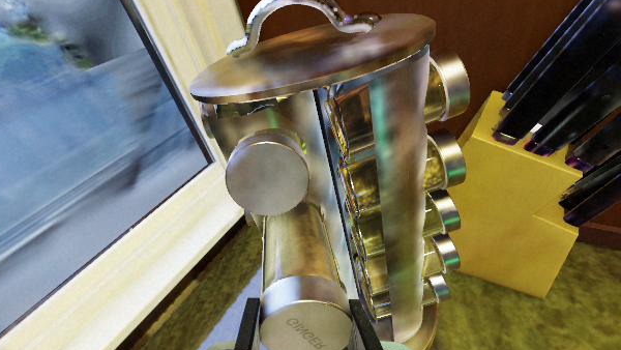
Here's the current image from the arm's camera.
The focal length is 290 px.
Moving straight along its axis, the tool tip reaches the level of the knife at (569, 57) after 7.8 cm.
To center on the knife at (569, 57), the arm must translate right.
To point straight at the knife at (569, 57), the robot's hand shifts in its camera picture up.
